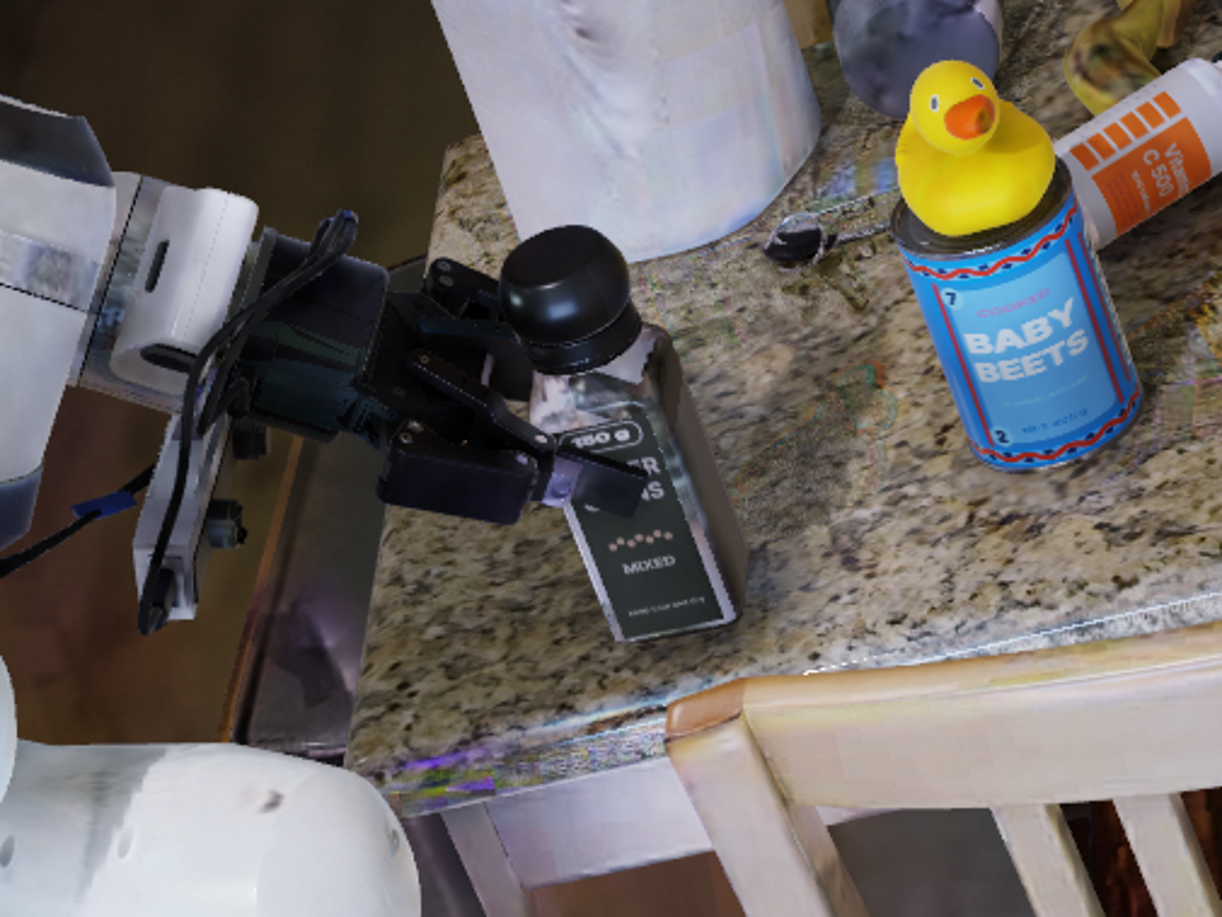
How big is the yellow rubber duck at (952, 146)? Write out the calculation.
Actual size ≈ 6.2 cm
Edge pixels: (910, 108), (1025, 213)
Size in the image = √((1025 - 910)² + (213 - 108)²) = 156 px
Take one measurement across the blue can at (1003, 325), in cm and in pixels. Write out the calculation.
Actual size ≈ 7.3 cm
Edge pixels: (936, 348), (1108, 290)
Size in the image = √((1108 - 936)² + (348 - 290)²) = 182 px
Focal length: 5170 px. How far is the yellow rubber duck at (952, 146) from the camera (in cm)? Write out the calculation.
Distance = focal length × actual size / size in the image = 5170 × 6.2 / 156 = 205.5 cm
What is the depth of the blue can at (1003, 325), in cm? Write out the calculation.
Distance = focal length × actual size / size in the image = 5170 × 7.3 / 182 = 207.4 cm
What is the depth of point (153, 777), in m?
1.714
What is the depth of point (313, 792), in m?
1.698
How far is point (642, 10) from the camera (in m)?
2.288
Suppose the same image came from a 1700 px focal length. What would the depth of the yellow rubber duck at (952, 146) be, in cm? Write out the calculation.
Distance = focal length × actual size / size in the image = 1700 × 6.2 / 156 = 67.6 cm
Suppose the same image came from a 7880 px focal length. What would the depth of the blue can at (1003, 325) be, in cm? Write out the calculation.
Distance = focal length × actual size / size in the image = 7880 × 7.3 / 182 = 316.1 cm
